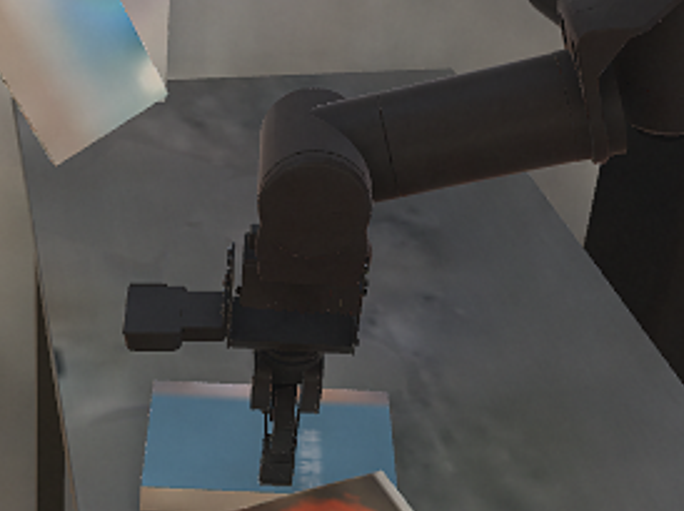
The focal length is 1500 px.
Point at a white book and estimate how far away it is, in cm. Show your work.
Pixel: (108, 76)
Edge pixels: (2, 82), (124, 9)
Size in pixels = sqrt((124 - 2)^2 + (82 - 9)^2) = 142 px
Real size ≈ 15.1 cm
Distance = focal length * real size / size in pixels = 1500 * 15.1 / 142 = 159.5 cm
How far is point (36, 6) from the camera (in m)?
1.561
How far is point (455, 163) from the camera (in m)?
0.995
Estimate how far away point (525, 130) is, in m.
0.985
